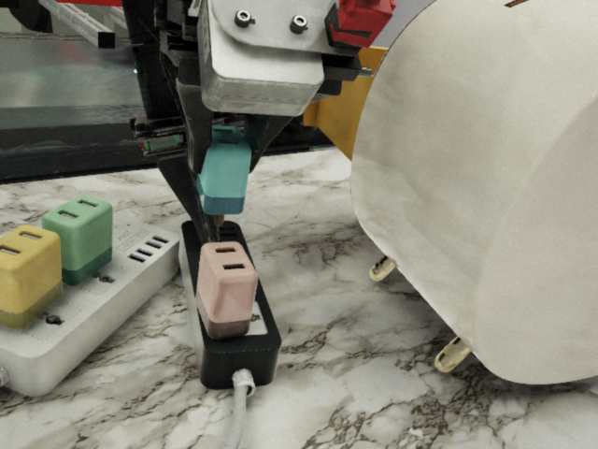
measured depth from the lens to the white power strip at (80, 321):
12.7 inches
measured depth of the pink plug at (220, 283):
12.0 inches
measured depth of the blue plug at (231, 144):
12.9 inches
